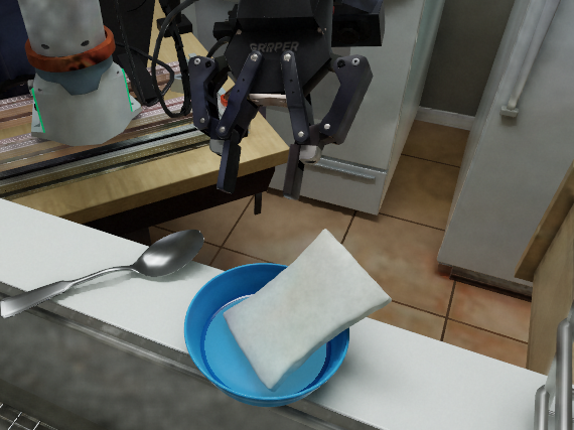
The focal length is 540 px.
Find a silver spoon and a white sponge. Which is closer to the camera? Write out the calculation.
Silver spoon: pixel (182, 249), depth ≈ 48.5 cm
White sponge: pixel (279, 317), depth ≈ 39.1 cm
Comparison: 39.1 < 48.5
Closer to the camera: white sponge
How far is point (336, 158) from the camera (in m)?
1.696
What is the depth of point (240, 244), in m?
1.771
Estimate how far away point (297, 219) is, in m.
1.839
